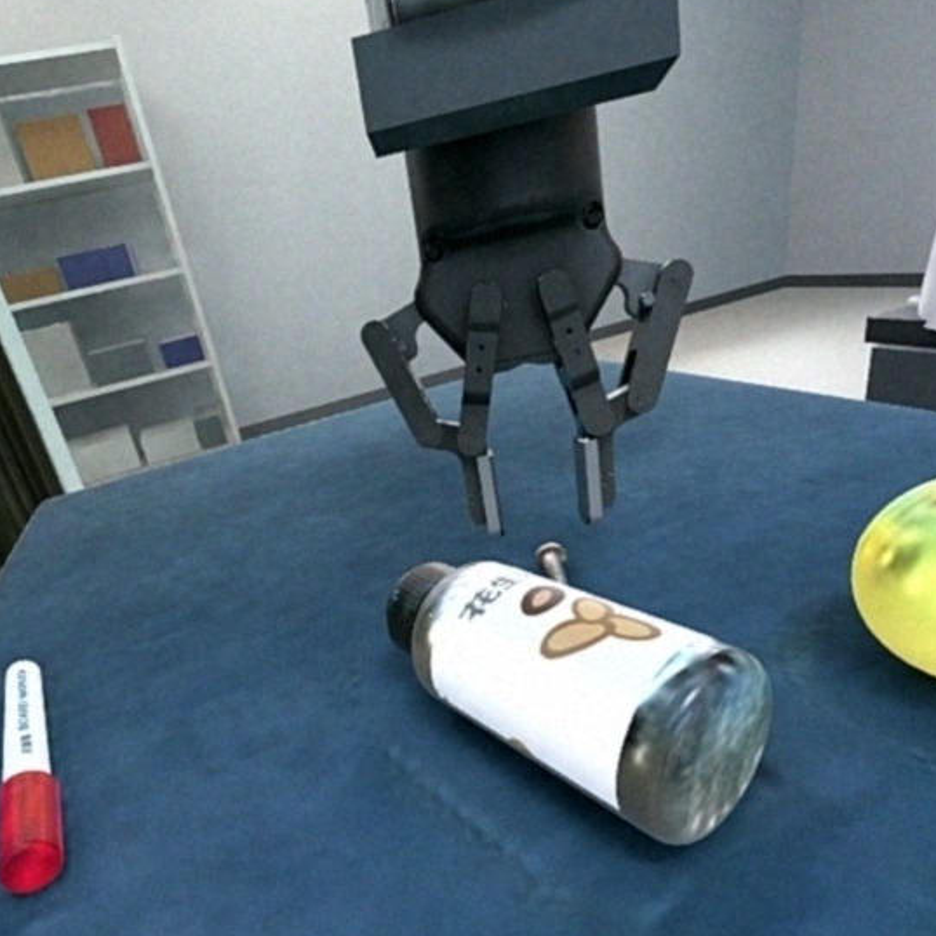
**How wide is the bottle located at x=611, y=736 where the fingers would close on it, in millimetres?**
52

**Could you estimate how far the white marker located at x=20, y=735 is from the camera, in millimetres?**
263

